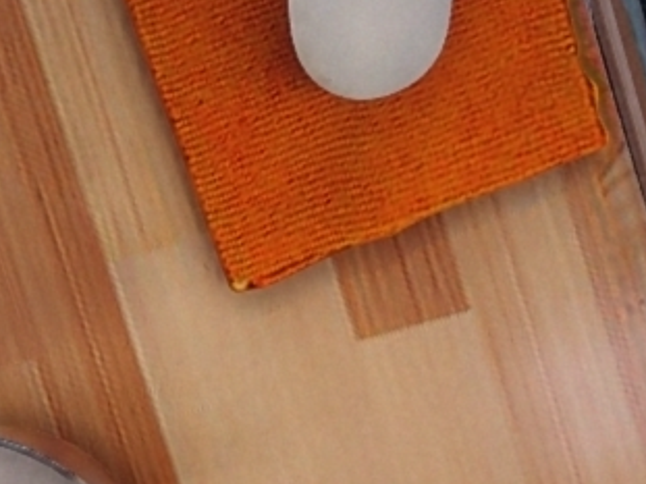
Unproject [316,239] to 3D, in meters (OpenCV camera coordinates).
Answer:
(-0.002, 0.000, 0.233)

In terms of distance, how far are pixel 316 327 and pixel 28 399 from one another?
84 millimetres

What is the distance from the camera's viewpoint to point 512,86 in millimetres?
229

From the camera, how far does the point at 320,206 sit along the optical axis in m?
0.232

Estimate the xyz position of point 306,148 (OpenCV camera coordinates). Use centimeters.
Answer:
(-0.5, -2.3, 23.1)

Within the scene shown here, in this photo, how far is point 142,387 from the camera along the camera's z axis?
24.5cm

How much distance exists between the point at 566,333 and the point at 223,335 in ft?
0.286

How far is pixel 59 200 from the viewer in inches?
9.49

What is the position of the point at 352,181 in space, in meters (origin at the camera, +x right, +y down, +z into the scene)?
(0.007, -0.015, 0.232)

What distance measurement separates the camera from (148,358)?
0.244 m

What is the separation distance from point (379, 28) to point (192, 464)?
129mm

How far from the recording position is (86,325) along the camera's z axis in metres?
0.244

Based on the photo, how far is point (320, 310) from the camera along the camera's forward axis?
24.2 centimetres

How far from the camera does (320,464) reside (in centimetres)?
24.6

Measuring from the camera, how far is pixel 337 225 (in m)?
0.233
